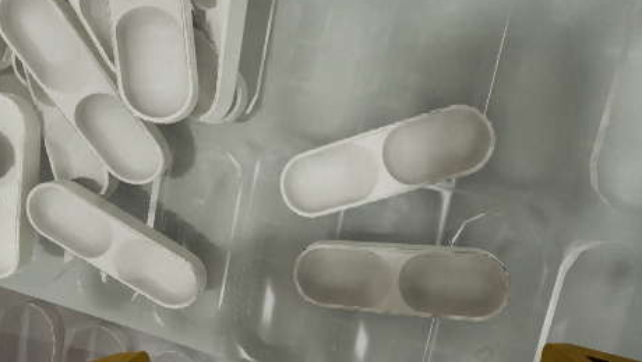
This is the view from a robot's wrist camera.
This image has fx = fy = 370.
Give your best guess for how wide the white insert at pixel (445, 297) is. Reply in plain English.
Answer: I'd say 2.1 cm.
How long is the white insert at pixel (445, 297), measured along its longest visible side? Reply in plain English.
Answer: 6.4 cm.
Find the depth of the white insert at pixel (445, 297). Reply in plain English.
Answer: Around 10.8 cm.
